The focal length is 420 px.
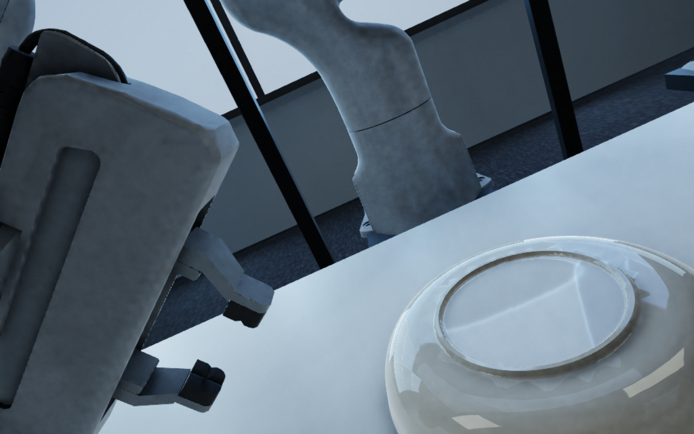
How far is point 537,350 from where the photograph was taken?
0.19m

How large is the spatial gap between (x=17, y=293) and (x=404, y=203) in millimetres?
386

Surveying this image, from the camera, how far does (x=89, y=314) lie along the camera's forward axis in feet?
0.60

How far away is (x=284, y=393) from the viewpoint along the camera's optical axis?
0.953ft

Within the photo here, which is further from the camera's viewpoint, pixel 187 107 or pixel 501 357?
pixel 501 357

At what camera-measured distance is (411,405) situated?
0.20 meters

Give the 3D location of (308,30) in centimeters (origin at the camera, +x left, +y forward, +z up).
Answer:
(4.0, 44.1, 19.7)

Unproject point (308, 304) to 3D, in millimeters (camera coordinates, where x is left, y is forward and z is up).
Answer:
(36, 391, -82)

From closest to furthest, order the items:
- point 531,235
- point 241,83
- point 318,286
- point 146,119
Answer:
point 146,119 < point 531,235 < point 318,286 < point 241,83

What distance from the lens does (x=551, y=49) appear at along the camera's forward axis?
130.3cm

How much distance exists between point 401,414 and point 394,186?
320 millimetres

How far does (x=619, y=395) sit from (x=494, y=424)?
0.05 meters

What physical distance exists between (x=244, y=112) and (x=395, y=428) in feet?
3.91

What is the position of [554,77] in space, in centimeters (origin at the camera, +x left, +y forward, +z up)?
(-66.1, 133.2, 44.5)

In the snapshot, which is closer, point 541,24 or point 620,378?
point 620,378

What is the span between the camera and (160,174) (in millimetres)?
161

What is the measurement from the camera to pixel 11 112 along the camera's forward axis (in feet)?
0.55

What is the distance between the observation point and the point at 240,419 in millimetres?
285

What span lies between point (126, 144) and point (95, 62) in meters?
0.03

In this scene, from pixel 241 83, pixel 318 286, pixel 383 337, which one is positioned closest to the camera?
pixel 383 337

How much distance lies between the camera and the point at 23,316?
186 mm

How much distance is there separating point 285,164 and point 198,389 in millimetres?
1172

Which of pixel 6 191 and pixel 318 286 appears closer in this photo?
pixel 6 191
